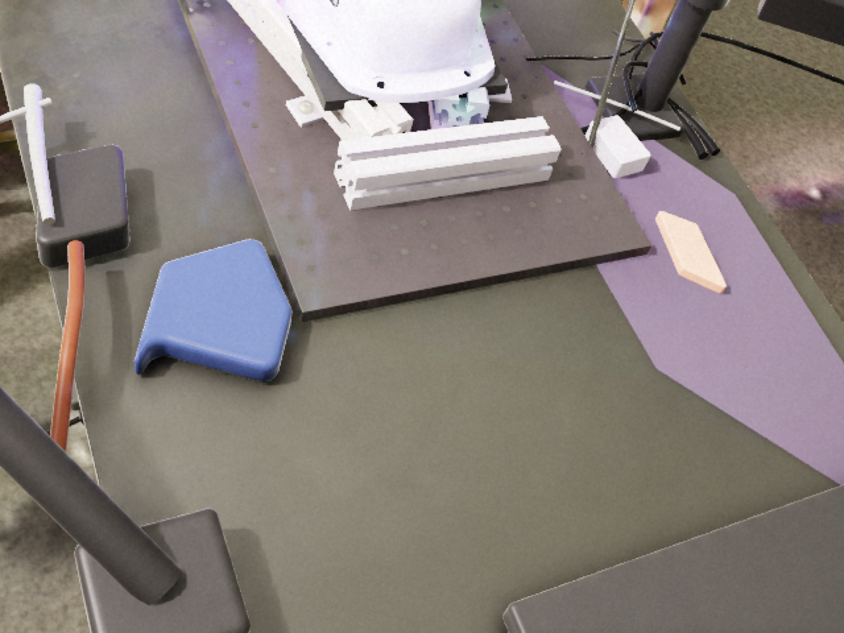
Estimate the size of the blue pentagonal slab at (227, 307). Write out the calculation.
Actual span ≈ 9.4 cm
Edge pixels: (150, 304), (292, 311)
Span in pixels = √((292 - 150)² + (311 - 304)²) = 142 px
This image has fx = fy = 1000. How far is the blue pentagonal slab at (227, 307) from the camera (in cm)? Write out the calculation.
Distance from the camera = focal length · actual span / span in pixels = 1000 · 9.4 / 142 = 66.2 cm
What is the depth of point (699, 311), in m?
0.830
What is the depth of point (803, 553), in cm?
69.0
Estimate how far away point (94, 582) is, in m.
0.546
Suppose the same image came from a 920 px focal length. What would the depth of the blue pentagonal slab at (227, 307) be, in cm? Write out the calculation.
Distance from the camera = focal length · actual span / span in pixels = 920 · 9.4 / 142 = 60.9 cm
